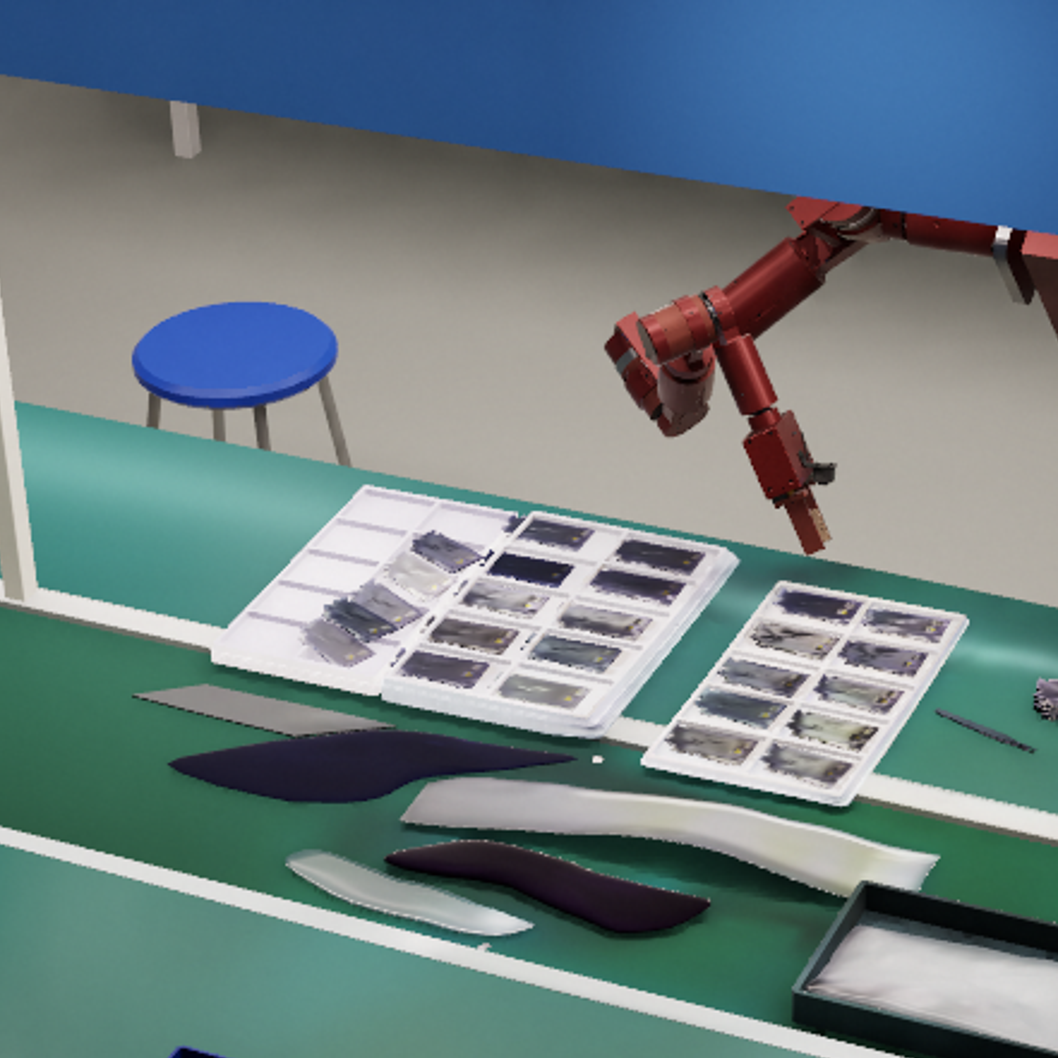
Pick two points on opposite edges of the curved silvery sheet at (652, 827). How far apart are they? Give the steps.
True size ≈ 56.1 cm
Endpoints: (424, 788), (928, 874)
Size in pixels = √((928 − 424)² + (874 − 788)²) = 511 px
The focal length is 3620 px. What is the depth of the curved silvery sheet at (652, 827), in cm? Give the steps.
Depth = focal length × true size ÷ size in pixels = 3620 × 56.1 ÷ 511 = 397.4 cm
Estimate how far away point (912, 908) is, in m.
3.713
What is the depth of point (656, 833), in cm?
383.4
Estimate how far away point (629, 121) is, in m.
3.399
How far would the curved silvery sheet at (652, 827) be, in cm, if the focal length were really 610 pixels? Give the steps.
Depth = focal length × true size ÷ size in pixels = 610 × 56.1 ÷ 511 = 67.0 cm
